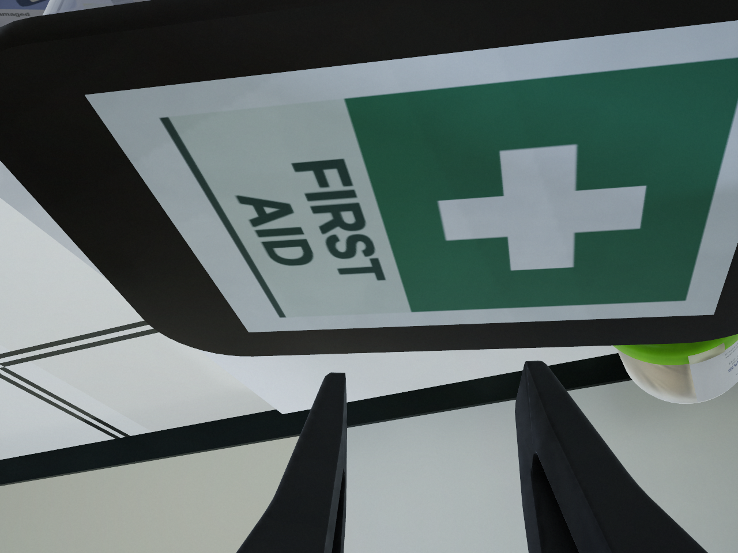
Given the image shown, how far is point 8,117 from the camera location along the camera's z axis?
0.160 m

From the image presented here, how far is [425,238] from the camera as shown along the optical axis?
18.5 cm

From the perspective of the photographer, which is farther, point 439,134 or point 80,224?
point 80,224

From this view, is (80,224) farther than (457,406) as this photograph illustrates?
No

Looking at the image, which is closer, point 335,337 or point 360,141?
point 360,141

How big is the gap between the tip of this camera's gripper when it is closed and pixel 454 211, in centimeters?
5.6

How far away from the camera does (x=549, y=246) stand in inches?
7.23

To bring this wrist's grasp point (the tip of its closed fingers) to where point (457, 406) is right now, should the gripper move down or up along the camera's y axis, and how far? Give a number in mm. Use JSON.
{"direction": "down", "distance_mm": 304}

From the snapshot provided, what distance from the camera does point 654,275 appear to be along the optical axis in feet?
0.625

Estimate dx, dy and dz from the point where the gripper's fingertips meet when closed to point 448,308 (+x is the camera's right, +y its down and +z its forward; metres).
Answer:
(0.011, -0.010, 0.080)

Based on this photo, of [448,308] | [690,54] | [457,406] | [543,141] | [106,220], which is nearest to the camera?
[690,54]

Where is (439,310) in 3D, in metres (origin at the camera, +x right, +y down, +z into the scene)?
(0.020, 0.010, 0.213)

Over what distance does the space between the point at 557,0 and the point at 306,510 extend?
0.091 m

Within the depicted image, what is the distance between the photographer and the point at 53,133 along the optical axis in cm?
16.3

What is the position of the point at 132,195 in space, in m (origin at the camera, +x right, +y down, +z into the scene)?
(-0.056, -0.019, 0.179)

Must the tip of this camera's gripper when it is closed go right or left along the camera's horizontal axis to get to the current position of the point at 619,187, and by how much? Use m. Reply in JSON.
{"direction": "right", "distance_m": 0.043}

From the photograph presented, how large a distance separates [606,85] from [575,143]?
0.052ft

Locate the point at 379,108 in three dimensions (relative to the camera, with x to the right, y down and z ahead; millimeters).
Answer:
(2, -33, 149)

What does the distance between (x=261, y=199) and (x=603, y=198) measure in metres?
0.078

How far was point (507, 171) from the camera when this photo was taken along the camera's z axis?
0.162 metres

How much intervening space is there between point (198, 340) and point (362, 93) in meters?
0.121

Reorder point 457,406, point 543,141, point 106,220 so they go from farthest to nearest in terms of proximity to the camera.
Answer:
point 457,406 → point 106,220 → point 543,141

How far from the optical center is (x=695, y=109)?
143 mm

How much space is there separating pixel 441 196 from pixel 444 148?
1.6 cm

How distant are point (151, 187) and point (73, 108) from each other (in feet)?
0.087

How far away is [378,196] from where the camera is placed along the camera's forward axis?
172mm

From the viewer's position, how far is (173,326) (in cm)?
23.3
